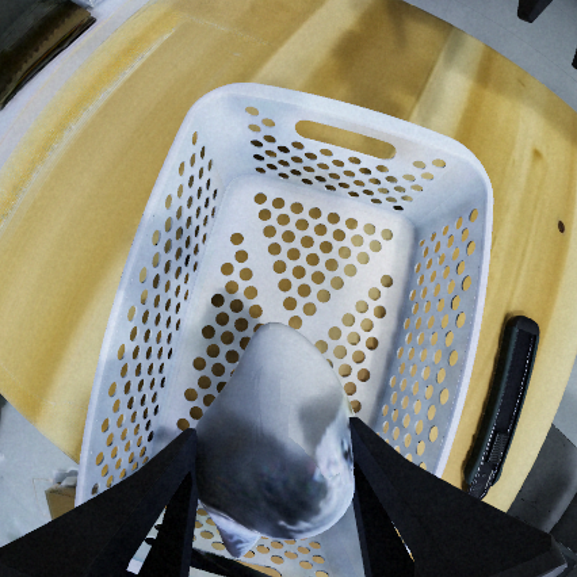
When you look at this photo, can you tell me which of the two, the brown carton located at column 48, row 45 or the white perforated basket located at column 466, row 176, is positioned farther away from the camera that took it?
1: the white perforated basket
2: the brown carton
Answer:
2
Give the depth of the black utility knife located at column 486, row 455 relative to the camera.
1: 21.6 cm
2: 46.2 cm
3: 98.7 cm
Answer:
1
What's the distance from my viewpoint to pixel column 350, row 331?
1: 23.7 cm
2: 45.5 cm
Answer:
1
what depth is pixel column 113, row 333 at
1: 24.1 cm
2: 14.9 cm
Answer:
2
